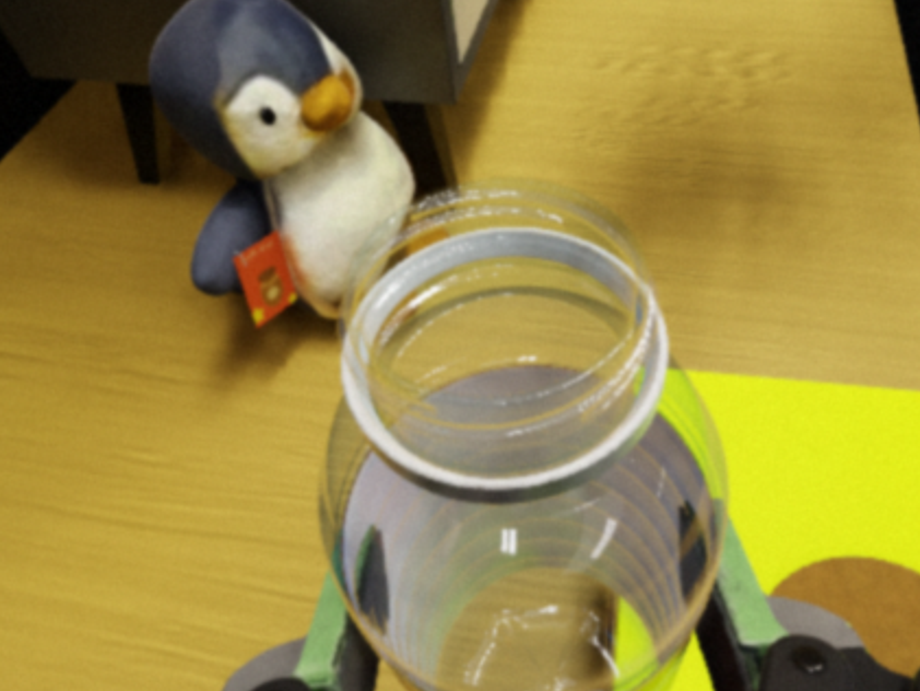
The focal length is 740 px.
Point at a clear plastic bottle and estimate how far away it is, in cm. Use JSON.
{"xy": [486, 484], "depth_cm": 7.9}
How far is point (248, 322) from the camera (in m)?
0.531
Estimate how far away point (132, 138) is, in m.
0.603
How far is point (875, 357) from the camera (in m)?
0.478
